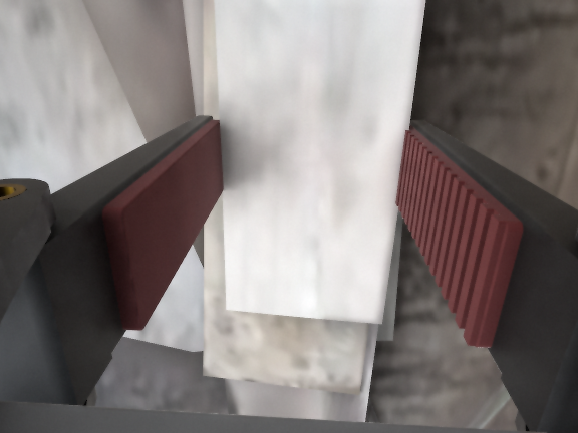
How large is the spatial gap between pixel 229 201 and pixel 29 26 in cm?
8.4

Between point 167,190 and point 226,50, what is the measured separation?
52 millimetres

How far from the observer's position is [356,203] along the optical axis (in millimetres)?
120

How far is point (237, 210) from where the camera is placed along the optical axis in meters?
0.128

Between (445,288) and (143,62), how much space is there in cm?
10.7

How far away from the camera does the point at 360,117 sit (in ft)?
0.360

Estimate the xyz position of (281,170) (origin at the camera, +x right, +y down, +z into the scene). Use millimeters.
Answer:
(-2, -13, 120)

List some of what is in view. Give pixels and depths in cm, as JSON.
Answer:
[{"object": "white wood strip", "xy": [299, 110], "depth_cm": 11.1}]

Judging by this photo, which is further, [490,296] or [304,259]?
[304,259]

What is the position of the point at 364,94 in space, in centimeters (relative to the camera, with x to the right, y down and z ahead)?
(2.0, -3.2, 10.7)

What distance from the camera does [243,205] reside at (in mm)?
127

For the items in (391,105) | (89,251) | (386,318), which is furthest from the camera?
(386,318)

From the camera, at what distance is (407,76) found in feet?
0.339

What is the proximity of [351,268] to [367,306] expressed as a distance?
15 mm

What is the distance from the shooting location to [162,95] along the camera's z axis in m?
0.129

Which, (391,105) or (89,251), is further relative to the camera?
(391,105)

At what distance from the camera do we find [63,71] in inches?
5.22

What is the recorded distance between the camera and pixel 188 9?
4.65 inches
